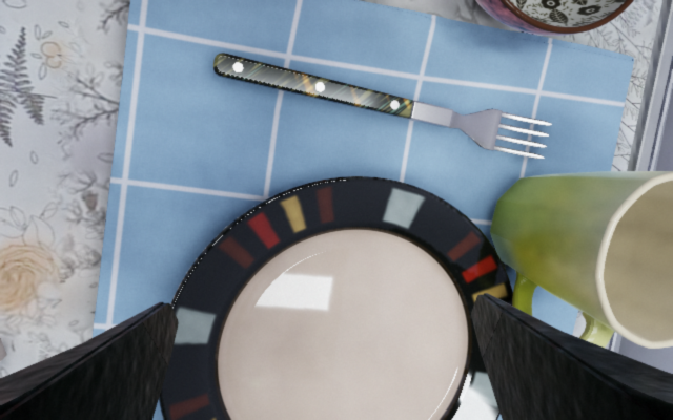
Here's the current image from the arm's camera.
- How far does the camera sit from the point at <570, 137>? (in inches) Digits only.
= 12.6
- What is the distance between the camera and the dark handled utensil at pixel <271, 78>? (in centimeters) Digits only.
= 26.1
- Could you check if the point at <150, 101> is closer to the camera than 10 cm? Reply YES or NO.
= NO
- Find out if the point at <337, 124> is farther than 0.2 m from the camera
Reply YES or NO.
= YES
